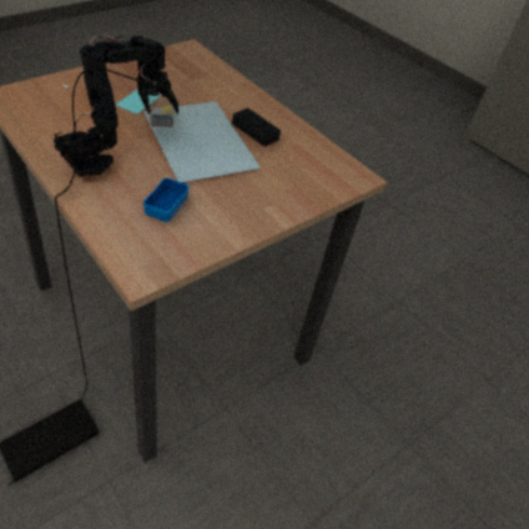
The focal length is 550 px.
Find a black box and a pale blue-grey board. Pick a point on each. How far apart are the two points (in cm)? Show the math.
Black box: at (256, 127), depth ~ 133.3 cm
Pale blue-grey board: at (189, 149), depth ~ 129.5 cm
Offset in the image plane ~ 17.0 cm
Depth offset = 133.3 - 129.5 = 3.8 cm
Straight-line distance = sqrt(offset in the image plane**2 + depth offset**2) = sqrt(17.0**2 + 3.8**2) = 17.4 cm
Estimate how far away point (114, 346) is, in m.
1.78
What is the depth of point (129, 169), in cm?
123.5
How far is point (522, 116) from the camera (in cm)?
245.9
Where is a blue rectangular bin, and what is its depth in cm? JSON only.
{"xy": [161, 197], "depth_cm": 116.9}
